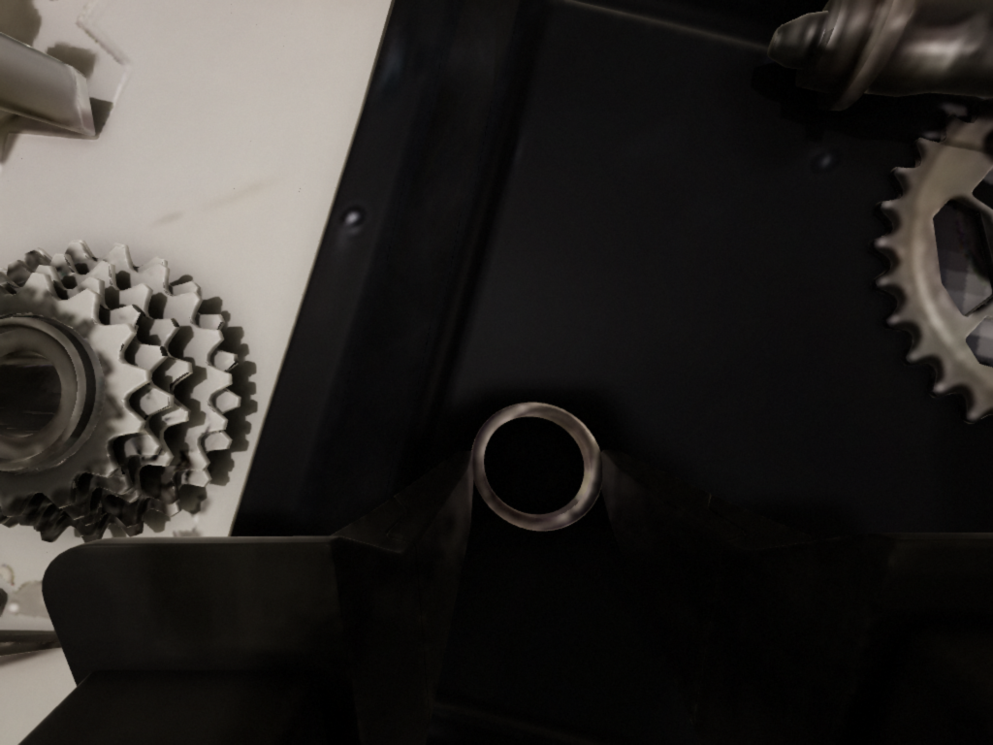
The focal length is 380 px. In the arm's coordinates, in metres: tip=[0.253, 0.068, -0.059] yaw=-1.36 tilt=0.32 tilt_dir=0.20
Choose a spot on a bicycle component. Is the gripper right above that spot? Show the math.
Bicycle component: at (43, 91)
Where the gripper would land: (526, 461)
Offset right in the picture ≈ -0.156 m
Offset up in the picture ≈ 0.121 m
Picture right, in the arm's axes = (cos(yaw), sin(yaw)) = (cos(-1.36), sin(-1.36)) = (0.209, -0.978)
Picture up, in the arm's axes = (-sin(yaw), cos(yaw)) = (0.978, 0.209)
Move = offset right × picture right + offset up × picture up = -0.156 × (0.209, -0.978) + 0.121 × (0.978, 0.209) = (0.086, 0.178) m
Target = tip + move = (0.253, 0.068) + (0.086, 0.178) = (0.339, 0.246) m
Distance to move = √(0.086² + 0.178²) = 0.198 m
Lined up (within 0.02 m)? 0.198 ≥ 0.02, so no
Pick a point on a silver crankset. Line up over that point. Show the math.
Silver crankset: at (961, 161)
Where the gripper would land: (526, 461)
Offset right in the picture ≈ 0.143 m
Offset up in the picture ≈ 0.096 m
Picture right, in the arm's axes = (cos(yaw), sin(yaw)) = (cos(-1.36), sin(-1.36)) = (0.209, -0.978)
Picture up, in the arm's axes = (-sin(yaw), cos(yaw)) = (0.978, 0.209)
Move = offset right × picture right + offset up × picture up = 0.143 × (0.209, -0.978) + 0.096 × (0.978, 0.209) = (0.124, -0.120) m
Target = tip + move = (0.253, 0.068) + (0.124, -0.120) = (0.377, -0.052) m
Distance to move = √(0.124² + (-0.120)²) = 0.173 m
Already lined up (within 0.02 m)? 0.173 ≥ 0.02, so no
